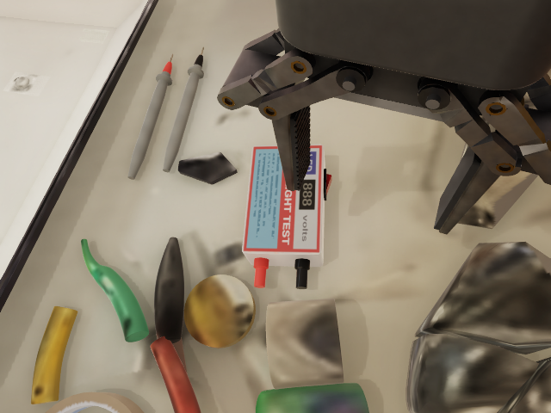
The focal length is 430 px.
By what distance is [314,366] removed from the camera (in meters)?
0.251

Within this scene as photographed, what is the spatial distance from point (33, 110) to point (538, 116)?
0.432m

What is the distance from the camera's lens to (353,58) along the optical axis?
0.440 feet

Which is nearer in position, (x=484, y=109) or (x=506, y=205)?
(x=484, y=109)

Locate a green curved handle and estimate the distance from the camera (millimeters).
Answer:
(131,319), 306 millimeters

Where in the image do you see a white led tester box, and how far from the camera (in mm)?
(274, 210), 311 mm

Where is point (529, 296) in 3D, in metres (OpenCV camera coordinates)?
(0.148, 0.052, 0.248)

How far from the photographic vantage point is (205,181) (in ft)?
1.192

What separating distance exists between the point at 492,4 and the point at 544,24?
0.014m

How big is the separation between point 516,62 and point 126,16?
43.6 centimetres

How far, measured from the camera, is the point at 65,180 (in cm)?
35.5

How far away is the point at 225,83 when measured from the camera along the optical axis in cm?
18.3

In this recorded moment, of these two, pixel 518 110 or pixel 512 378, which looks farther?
pixel 512 378

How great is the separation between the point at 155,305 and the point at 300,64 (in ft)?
0.743

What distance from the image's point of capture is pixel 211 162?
0.366 meters

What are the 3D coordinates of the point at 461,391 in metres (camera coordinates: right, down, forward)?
(0.099, 0.099, 0.228)

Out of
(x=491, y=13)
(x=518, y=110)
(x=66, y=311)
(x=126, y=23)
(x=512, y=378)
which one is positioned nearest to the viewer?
(x=491, y=13)

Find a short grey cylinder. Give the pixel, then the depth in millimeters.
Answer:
(289, 335), 254 millimeters

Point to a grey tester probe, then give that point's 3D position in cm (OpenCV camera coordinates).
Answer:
(151, 121), at (-11.3, -7.7, 38.9)

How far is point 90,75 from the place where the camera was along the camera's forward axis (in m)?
0.434

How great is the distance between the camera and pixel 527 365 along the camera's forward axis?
0.771ft
